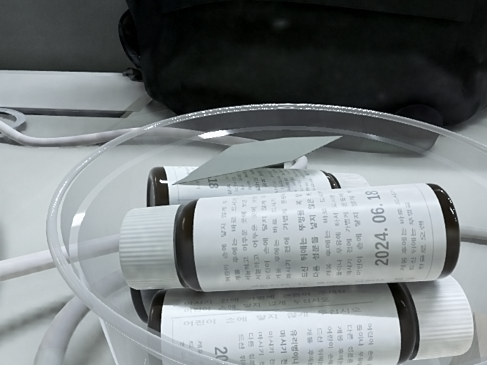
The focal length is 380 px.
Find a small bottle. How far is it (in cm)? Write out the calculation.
Location: (314, 220)
Edges: (175, 248), (459, 229)
Size in pixels = √((459 - 175)² + (248 - 229)²) = 285 px
True size ≈ 6.3 cm
Distance = focal length × true size / size in pixels = 380 × 6.3 / 285 = 8.4 cm
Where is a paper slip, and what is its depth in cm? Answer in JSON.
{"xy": [288, 149], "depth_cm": 12.7}
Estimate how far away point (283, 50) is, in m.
0.279
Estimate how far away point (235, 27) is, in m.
0.274
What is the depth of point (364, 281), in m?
0.088
